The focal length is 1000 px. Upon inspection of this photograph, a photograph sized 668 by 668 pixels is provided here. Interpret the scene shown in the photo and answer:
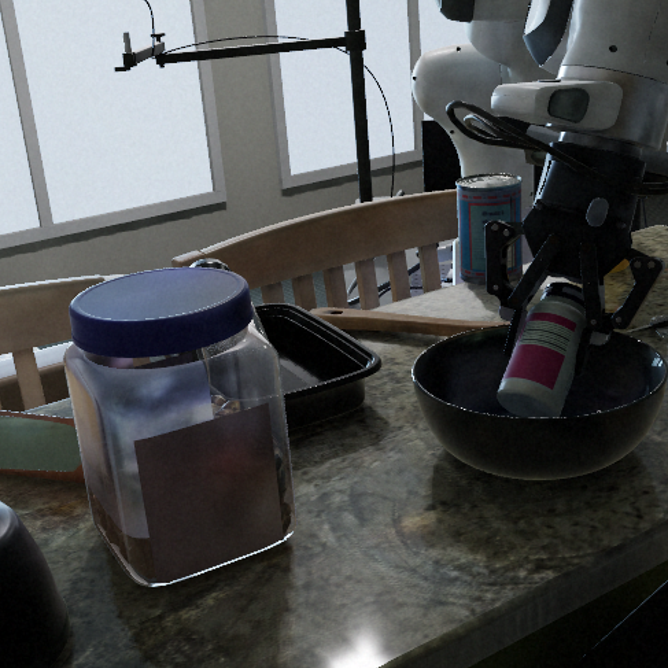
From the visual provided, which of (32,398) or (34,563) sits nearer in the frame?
(34,563)

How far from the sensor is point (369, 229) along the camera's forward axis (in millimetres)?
1239

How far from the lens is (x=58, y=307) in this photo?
40.46 inches

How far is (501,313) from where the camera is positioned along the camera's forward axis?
79.7 centimetres

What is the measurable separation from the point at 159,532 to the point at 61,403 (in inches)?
13.58

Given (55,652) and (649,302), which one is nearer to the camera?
(55,652)

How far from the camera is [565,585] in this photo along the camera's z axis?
0.60m

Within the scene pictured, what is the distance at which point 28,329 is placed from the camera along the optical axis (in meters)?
1.02

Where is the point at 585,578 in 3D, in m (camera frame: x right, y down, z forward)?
(0.154, 0.150, 0.614)

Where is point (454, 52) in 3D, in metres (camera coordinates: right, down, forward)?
(0.178, -0.414, 1.469)

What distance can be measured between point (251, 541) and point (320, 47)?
5.015 ft

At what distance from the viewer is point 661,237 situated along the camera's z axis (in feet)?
4.14

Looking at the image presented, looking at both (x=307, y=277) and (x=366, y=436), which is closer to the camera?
(x=366, y=436)

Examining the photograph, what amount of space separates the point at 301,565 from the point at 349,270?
1.38m

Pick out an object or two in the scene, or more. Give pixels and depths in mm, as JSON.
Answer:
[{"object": "clear jar", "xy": [155, 472], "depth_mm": 594}]

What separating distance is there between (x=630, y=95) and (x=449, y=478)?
0.30 meters

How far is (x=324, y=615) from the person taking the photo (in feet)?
1.93

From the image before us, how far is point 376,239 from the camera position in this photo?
49.03 inches
